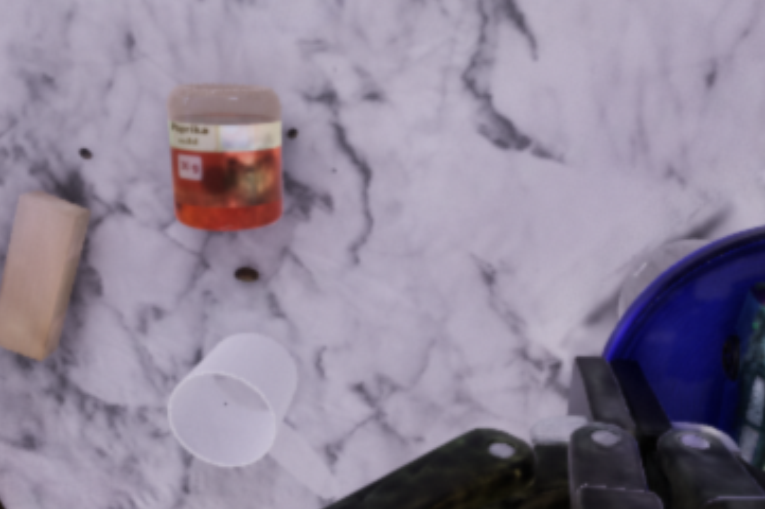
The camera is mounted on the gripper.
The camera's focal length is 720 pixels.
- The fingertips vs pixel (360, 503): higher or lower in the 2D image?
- Higher.
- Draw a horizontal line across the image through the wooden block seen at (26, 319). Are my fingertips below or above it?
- Below.
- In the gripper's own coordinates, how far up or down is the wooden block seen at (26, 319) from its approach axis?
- Down: 3.9 cm.
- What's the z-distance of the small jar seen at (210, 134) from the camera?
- 27.2 cm.
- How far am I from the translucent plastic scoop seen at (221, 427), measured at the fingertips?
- 22.5 cm.
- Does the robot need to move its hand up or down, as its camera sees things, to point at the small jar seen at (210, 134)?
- Up.
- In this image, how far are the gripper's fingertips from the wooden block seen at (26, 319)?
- 28.2 cm.
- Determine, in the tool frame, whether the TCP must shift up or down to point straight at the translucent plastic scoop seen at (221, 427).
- Down.
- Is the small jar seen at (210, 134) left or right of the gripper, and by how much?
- Left: 13.1 cm.
